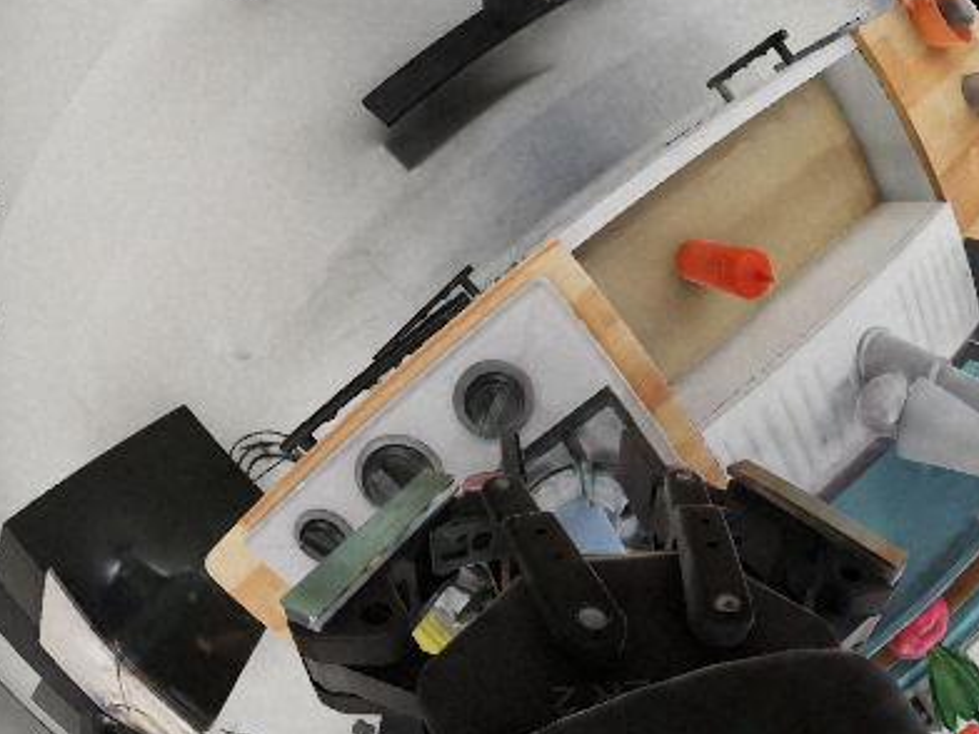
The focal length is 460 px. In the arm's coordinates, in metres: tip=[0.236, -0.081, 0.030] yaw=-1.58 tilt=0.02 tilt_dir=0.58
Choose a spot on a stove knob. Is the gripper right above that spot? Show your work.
Stove knob: at (495, 413)
Spot straight below the gripper: (542, 380)
Error right in the picture ≈ -0.028 m
Error up in the picture ≈ -0.012 m
Picture right, in the arm's axes = (cos(yaw), sin(yaw)) = (cos(-1.58), sin(-1.58)) = (-0.009, -1.000)
Picture up, in the arm's axes = (-sin(yaw), cos(yaw)) = (1.000, -0.009)
Move = error right × picture right + error up × picture up = -0.028 × (-0.009, -1.000) + (-0.012) × (1.000, -0.009) = (-0.012, 0.028) m
New position = tip + move = (0.236, -0.081) + (-0.012, 0.028) = (0.224, -0.053) m
Length of the move = √((-0.012)² + 0.028²) = 0.030 m
Lined up (within 0.02 m)? 0.030 ≥ 0.02, so no
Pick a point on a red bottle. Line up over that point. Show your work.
Red bottle: at (725, 258)
Spot straight below the gripper: (542, 380)
Error right in the picture ≈ 0.121 m
Error up in the picture ≈ 0.078 m
Picture right, in the arm's axes = (cos(yaw), sin(yaw)) = (cos(-1.58), sin(-1.58)) = (-0.009, -1.000)
Picture up, in the arm's axes = (-sin(yaw), cos(yaw)) = (1.000, -0.009)
Move = error right × picture right + error up × picture up = 0.121 × (-0.009, -1.000) + 0.078 × (1.000, -0.009) = (0.077, -0.122) m
New position = tip + move = (0.236, -0.081) + (0.077, -0.122) = (0.313, -0.203) m
Length of the move = √(0.077² + (-0.122)²) = 0.144 m
Lined up before moving (within 0.02 m)? 0.144 ≥ 0.02, so no
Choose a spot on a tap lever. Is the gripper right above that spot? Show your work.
Tap lever: at (882, 415)
Spot straight below the gripper: (542, 380)
Error right in the picture ≈ 0.227 m
Error up in the picture ≈ -0.006 m
Picture right, in the arm's axes = (cos(yaw), sin(yaw)) = (cos(-1.58), sin(-1.58)) = (-0.009, -1.000)
Picture up, in the arm's axes = (-sin(yaw), cos(yaw)) = (1.000, -0.009)
Move = error right × picture right + error up × picture up = 0.227 × (-0.009, -1.000) + (-0.006) × (1.000, -0.009) = (-0.008, -0.227) m
New position = tip + move = (0.236, -0.081) + (-0.008, -0.227) = (0.228, -0.308) m
Length of the move = √((-0.008)² + (-0.227)²) = 0.227 m
Lined up (within 0.02 m)? 0.227 ≥ 0.02, so no
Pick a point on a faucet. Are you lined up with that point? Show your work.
Faucet: at (892, 360)
Spot straight below the gripper: (542, 380)
Error right in the picture ≈ 0.251 m
Error up in the picture ≈ 0.027 m
Picture right, in the arm's axes = (cos(yaw), sin(yaw)) = (cos(-1.58), sin(-1.58)) = (-0.009, -1.000)
Picture up, in the arm's axes = (-sin(yaw), cos(yaw)) = (1.000, -0.009)
Move = error right × picture right + error up × picture up = 0.251 × (-0.009, -1.000) + 0.027 × (1.000, -0.009) = (0.025, -0.251) m
New position = tip + move = (0.236, -0.081) + (0.025, -0.251) = (0.261, -0.332) m
Length of the move = √(0.025² + (-0.251)²) = 0.252 m
Lined up (within 0.02 m)? 0.252 ≥ 0.02, so no
